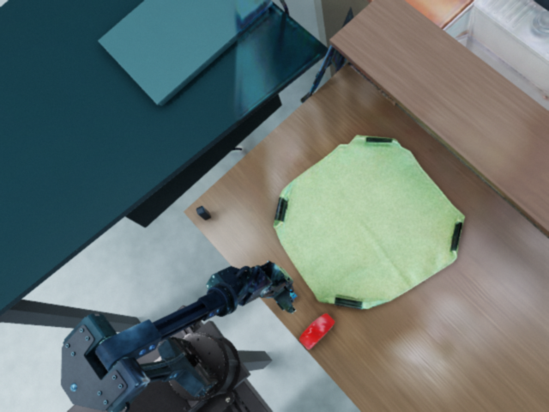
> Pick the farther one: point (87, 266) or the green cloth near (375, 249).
point (87, 266)
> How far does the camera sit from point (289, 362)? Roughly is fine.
about 1.61 m
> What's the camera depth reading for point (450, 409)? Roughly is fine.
about 0.83 m
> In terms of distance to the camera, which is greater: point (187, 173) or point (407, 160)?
point (187, 173)
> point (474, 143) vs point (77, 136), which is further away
point (77, 136)
